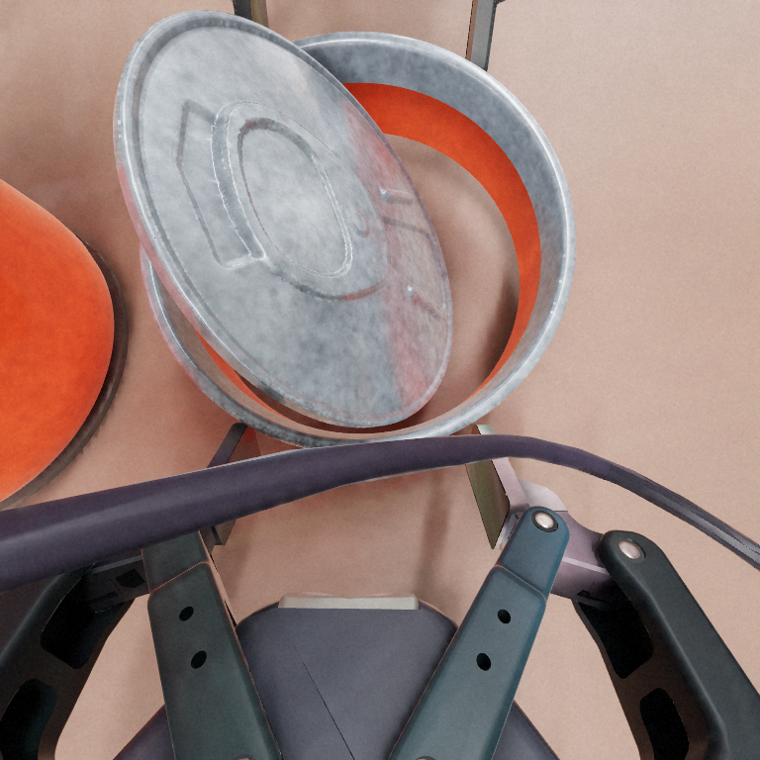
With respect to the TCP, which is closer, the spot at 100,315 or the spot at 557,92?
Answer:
spot at 100,315
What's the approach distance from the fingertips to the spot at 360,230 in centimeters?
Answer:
1.6
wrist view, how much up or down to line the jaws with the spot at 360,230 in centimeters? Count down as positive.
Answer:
-7.3
